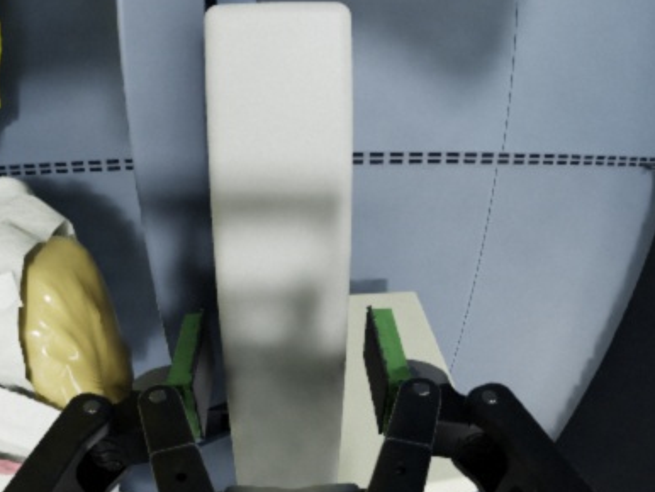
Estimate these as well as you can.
> The surface at <428, 257> and the surface at <270, 73>: which one is nearer to the camera?
surface at <270, 73>
> Am I right that the surface at <63, 5> is closer to the camera than the surface at <202, 260>, or not?
no
> i need the depth for the surface at <134, 328>
[m] Number only.
0.624
> Say how far the surface at <63, 5> is from the surface at <598, 367>. [m] Number only.
1.119
> Estimate how far from the lens the surface at <70, 277> is. [m] Number only.
0.245
> Camera distance of the surface at <598, 367>, in m? Number only.
0.816
